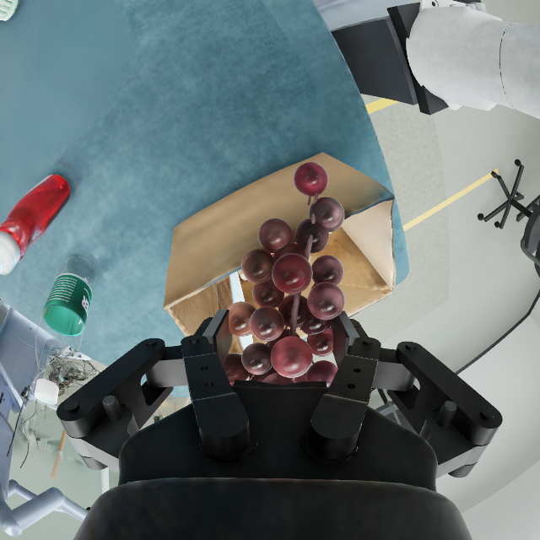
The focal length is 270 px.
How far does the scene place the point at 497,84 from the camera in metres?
0.157

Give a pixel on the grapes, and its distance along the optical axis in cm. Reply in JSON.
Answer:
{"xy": [277, 368], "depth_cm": 11.4}

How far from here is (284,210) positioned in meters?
0.264

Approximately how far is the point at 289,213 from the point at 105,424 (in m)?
0.230

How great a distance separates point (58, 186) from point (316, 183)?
30.9cm

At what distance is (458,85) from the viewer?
0.215 metres

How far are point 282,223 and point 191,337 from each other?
2.97 inches

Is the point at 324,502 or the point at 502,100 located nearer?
the point at 324,502

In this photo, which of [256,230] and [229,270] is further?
[256,230]

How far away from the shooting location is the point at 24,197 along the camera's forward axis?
0.197 metres

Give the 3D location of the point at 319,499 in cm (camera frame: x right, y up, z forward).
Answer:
(0.5, -2.4, 2.1)

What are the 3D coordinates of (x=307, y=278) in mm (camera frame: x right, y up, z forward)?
(17, -4, 123)

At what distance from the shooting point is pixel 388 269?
0.293 meters

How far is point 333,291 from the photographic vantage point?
128 millimetres

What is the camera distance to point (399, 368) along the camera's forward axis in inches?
3.77

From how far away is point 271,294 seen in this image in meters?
0.142

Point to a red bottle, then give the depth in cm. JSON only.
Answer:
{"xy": [27, 220], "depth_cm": 18.9}

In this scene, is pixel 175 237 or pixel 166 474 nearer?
pixel 166 474

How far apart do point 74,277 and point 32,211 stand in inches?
4.97
